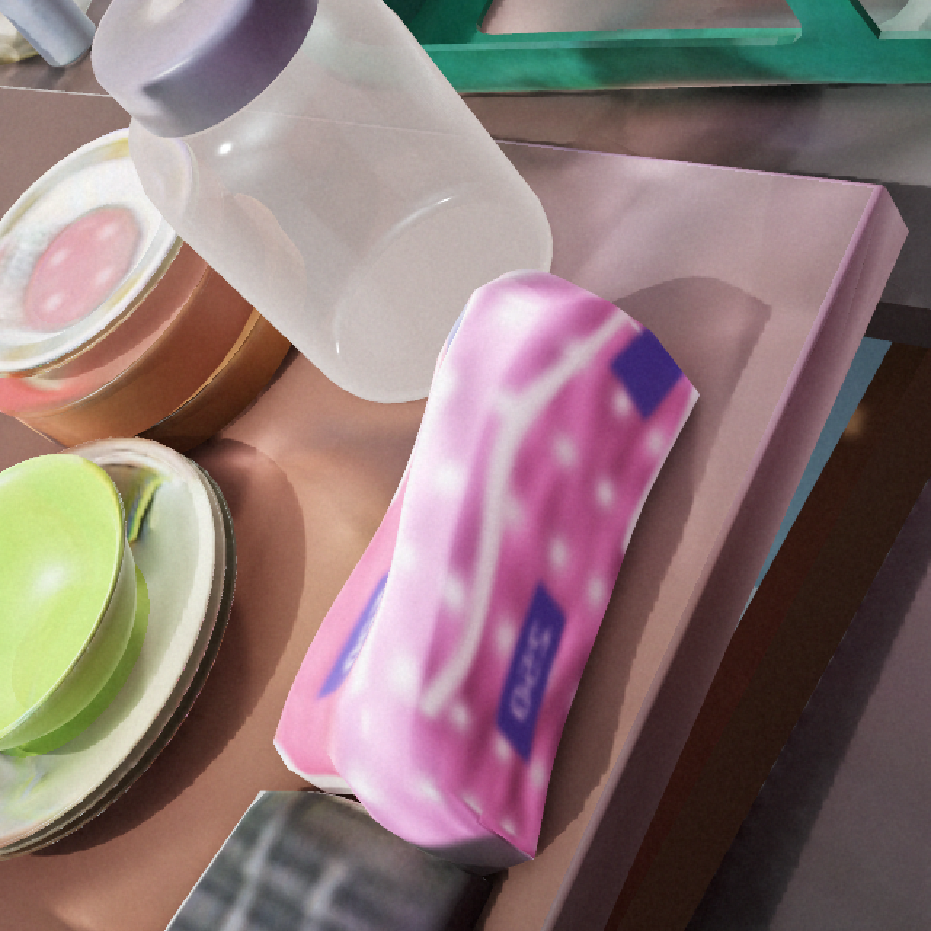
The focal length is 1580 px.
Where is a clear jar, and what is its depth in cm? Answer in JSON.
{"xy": [374, 208], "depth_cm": 62.3}
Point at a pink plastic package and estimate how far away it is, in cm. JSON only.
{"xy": [512, 588], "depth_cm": 54.9}
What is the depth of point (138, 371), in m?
0.729
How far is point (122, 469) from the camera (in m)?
0.739
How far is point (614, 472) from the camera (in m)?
0.593
